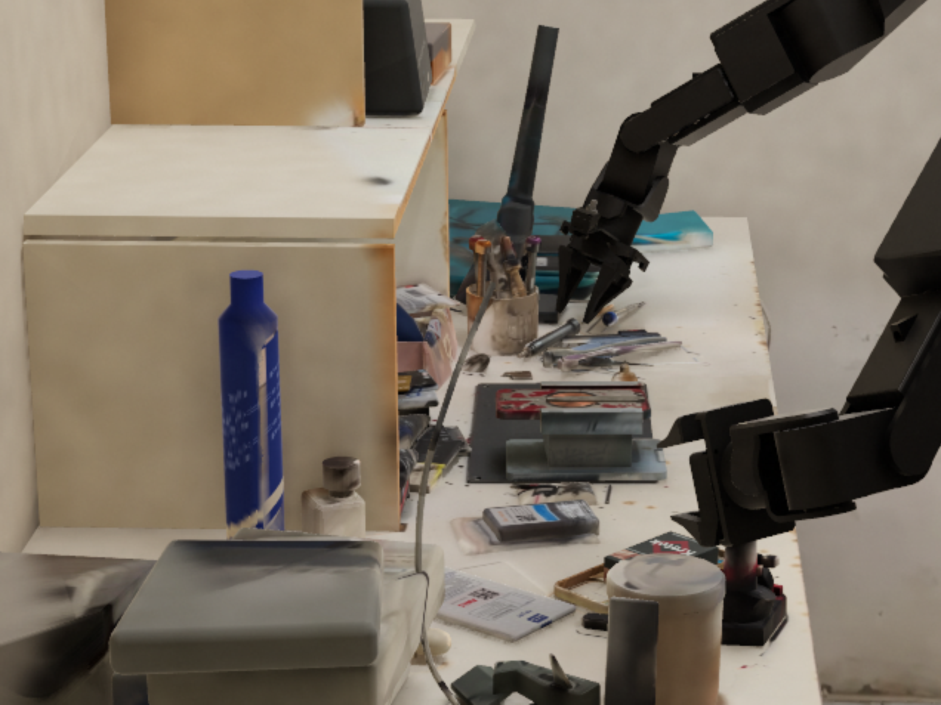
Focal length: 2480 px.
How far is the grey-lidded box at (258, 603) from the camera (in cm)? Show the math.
Physical size ~ 18.5 cm
Opposite edges: (127, 608), (381, 599)
Size in pixels = sqrt((381 - 127)**2 + (608 - 599)**2) = 254 px
Distance from the camera = focal length * physical size / size in pixels = 2480 * 18.5 / 254 = 180.6 cm
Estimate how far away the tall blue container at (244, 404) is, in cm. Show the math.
Physical size ~ 5.3 cm
Opposite edges: (222, 405), (280, 403)
Size in pixels = sqrt((280 - 222)**2 + (405 - 403)**2) = 58 px
Distance from the camera = focal length * physical size / size in pixels = 2480 * 5.3 / 58 = 226.6 cm
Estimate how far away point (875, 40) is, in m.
2.841
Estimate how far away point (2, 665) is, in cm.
189.8
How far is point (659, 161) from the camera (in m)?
2.970
